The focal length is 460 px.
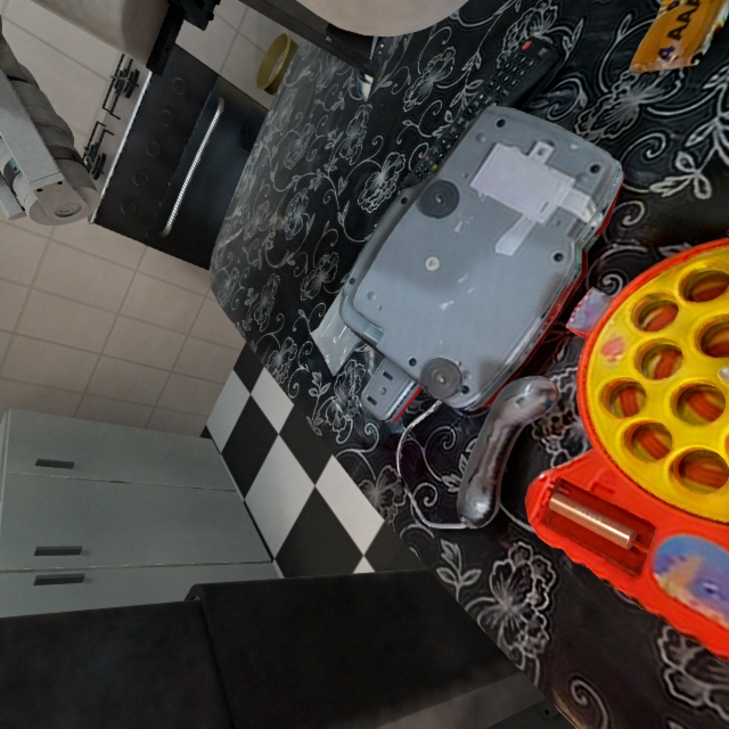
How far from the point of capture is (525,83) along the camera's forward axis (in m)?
0.362

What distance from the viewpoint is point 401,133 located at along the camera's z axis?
0.501 m

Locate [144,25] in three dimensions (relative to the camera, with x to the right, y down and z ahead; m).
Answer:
(-0.105, -0.162, 0.219)

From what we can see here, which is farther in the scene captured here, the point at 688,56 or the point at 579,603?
the point at 688,56

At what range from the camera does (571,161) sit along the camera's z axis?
290 millimetres

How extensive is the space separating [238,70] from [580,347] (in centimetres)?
191.1

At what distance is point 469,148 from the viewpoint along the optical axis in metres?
0.316

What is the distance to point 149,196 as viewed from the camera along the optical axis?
1.266 metres

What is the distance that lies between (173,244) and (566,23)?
1.216 meters

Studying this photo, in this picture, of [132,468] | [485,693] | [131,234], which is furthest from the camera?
[132,468]

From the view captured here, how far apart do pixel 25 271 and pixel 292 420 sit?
110.8cm

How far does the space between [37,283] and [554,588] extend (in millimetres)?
1998

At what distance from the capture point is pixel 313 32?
213 mm

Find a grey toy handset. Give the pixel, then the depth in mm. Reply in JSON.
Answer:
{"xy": [532, 400], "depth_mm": 279}

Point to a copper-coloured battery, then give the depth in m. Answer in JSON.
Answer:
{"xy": [578, 510], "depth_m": 0.249}

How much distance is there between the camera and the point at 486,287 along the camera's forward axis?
30.5 centimetres

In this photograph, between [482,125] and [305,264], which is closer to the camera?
[482,125]

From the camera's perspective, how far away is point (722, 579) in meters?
0.202

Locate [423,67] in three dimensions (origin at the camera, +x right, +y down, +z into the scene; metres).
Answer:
(0.064, -0.325, 0.503)
